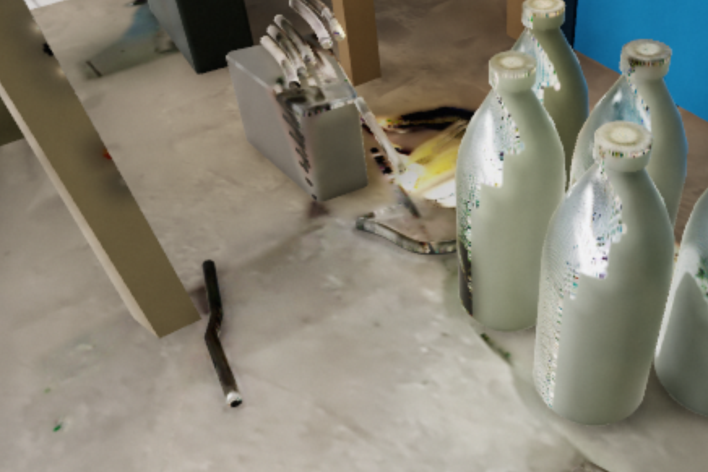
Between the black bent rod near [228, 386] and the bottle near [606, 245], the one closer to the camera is the bottle.
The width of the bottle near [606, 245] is 0.09 meters.
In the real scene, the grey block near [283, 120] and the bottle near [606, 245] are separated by 0.43 meters, point to point.
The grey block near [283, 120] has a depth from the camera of 0.79 meters.
